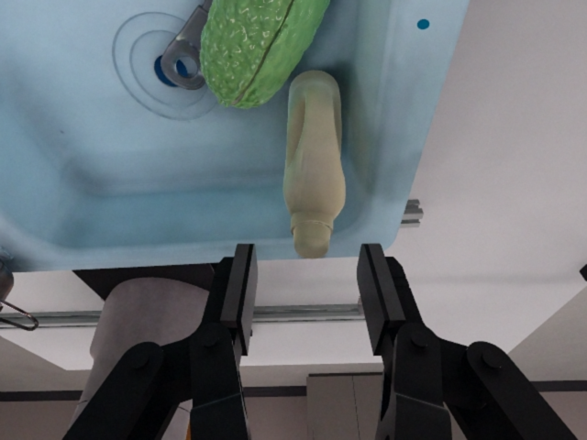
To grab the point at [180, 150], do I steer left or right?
left

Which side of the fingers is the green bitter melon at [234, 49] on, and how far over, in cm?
3.1cm left

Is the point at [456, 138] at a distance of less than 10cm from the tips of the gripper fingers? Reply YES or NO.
NO

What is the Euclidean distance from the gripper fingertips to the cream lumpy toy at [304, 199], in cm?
roughly 3.0cm

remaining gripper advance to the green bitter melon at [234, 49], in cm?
roughly 6.0cm

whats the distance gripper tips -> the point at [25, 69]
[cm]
roughly 19.1cm

